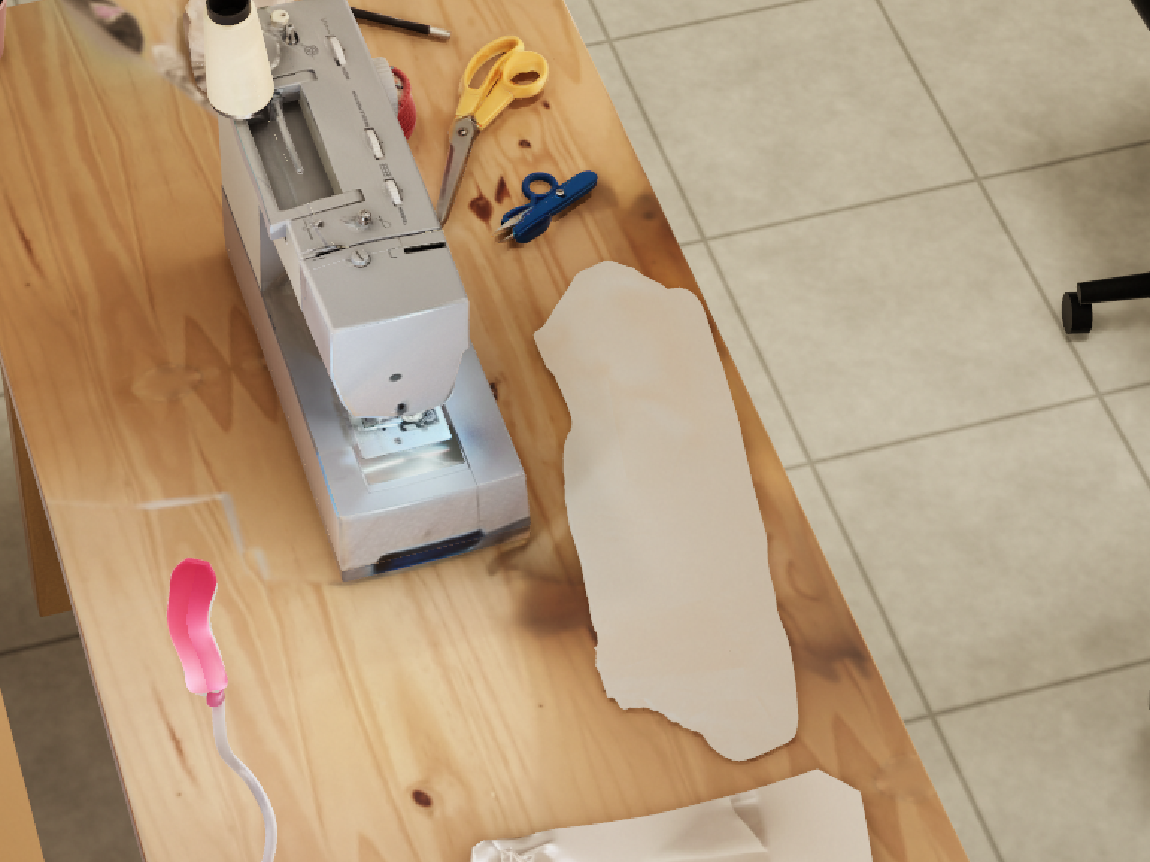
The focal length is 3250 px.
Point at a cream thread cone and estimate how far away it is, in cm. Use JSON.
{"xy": [227, 20], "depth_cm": 255.5}
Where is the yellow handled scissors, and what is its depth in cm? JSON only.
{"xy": [506, 67], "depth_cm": 304.7}
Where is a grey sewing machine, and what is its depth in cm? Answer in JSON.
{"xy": [352, 376], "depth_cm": 253.9}
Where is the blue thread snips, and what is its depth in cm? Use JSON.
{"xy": [555, 200], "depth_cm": 294.4}
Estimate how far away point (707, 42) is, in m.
4.19
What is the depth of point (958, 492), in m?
3.71
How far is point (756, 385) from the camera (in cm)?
381.7
